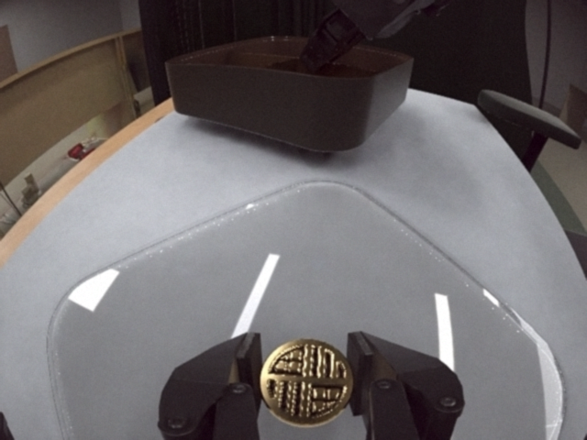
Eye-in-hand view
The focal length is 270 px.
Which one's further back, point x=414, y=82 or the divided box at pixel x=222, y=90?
Point x=414, y=82.
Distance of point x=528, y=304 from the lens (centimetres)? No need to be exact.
13 cm.
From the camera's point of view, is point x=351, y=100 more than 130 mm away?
Yep.
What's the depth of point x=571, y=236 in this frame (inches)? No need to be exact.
14 in.
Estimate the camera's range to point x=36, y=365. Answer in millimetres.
97 mm.
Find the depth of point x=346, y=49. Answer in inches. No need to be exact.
10 in.
